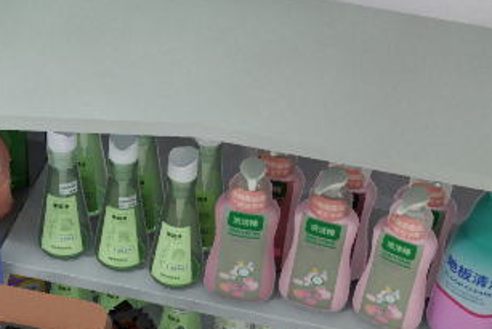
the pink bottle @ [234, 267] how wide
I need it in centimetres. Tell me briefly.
It measures about 9 centimeters.

